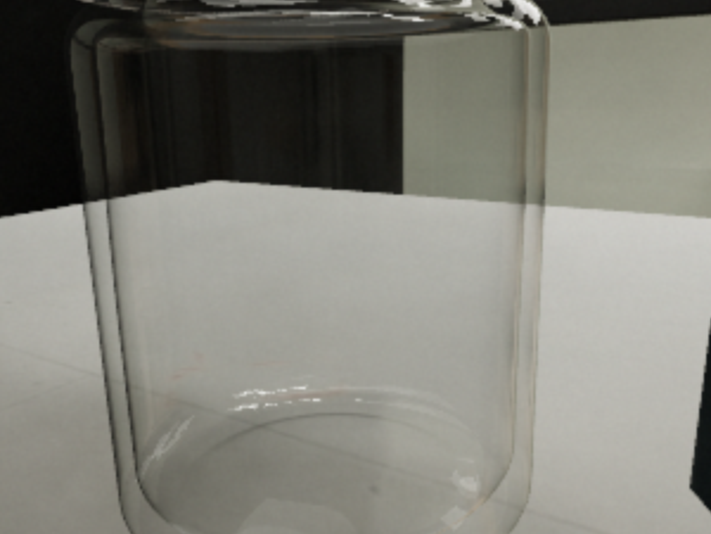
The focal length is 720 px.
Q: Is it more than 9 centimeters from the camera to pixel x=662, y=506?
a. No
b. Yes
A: b
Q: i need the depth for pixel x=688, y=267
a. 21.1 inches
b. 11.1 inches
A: b
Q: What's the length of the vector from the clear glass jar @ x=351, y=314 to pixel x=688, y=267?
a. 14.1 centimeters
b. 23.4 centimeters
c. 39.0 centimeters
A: b
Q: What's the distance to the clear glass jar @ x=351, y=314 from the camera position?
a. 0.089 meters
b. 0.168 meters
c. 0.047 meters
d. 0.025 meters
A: a
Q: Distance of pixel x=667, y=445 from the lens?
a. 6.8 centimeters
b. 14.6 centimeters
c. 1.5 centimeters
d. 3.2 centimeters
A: b
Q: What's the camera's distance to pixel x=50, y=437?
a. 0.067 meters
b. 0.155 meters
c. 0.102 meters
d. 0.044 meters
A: b
